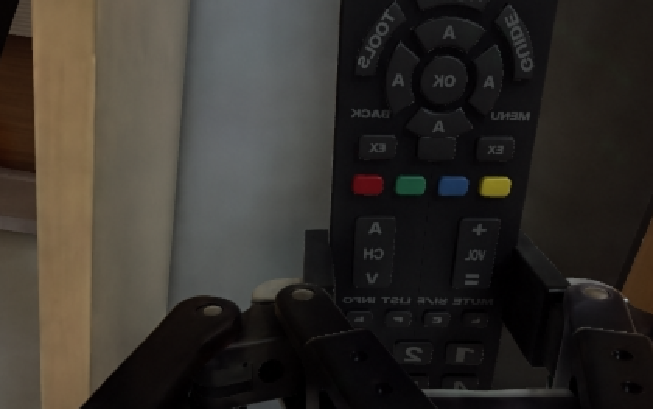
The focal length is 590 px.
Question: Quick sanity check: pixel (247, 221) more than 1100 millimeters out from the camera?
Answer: No

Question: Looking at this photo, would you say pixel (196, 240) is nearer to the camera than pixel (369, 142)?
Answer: No

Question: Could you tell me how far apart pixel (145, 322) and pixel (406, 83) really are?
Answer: 323 millimeters

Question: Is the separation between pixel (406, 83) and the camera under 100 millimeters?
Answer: No

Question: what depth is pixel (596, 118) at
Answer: 427 millimeters

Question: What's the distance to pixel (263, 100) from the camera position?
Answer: 422 millimeters

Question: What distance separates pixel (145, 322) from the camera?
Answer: 405 millimeters

